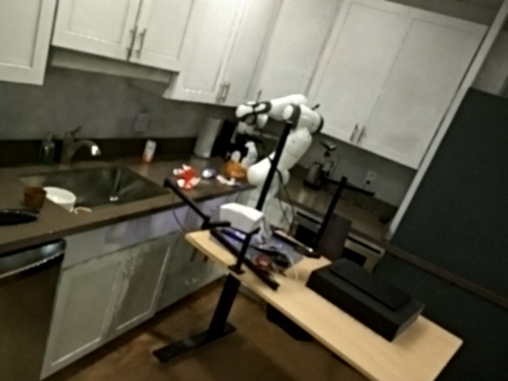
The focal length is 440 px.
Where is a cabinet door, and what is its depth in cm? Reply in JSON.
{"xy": [88, 285], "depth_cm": 197.1}
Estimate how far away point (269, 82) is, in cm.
314.2
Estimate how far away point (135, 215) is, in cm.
201.0
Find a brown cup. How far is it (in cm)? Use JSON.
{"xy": [31, 195], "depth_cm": 168.2}
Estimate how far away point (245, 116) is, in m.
2.328
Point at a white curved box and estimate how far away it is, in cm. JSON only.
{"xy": [240, 219], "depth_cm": 179.4}
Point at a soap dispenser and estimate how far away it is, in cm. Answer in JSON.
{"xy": [45, 158], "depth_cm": 214.8}
